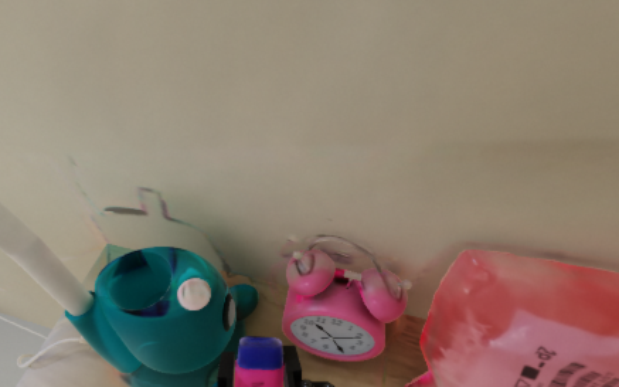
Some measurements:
Q: Guess how far the teal pen holder at pixel [160, 312] is from the lens. In centimetres, please. Roughly is fine. Digits only.
A: 22
Q: Say the depth of the pink alarm clock at pixel [354, 319]. In centimetres, please. Roughly is fine. Digits only.
A: 25
Q: What's the distance to pixel [152, 345] from the camera position (centimetres)? Roughly is fine. Digits only.
A: 23
Q: Is the camera more than 10 centimeters away from pixel [561, 302]? Answer yes or no.
A: Yes.
Q: How far is pixel [353, 294] from the teal pen holder at pixel [160, 312] (centimetres)? Roughly is fine. Digits only.
A: 15
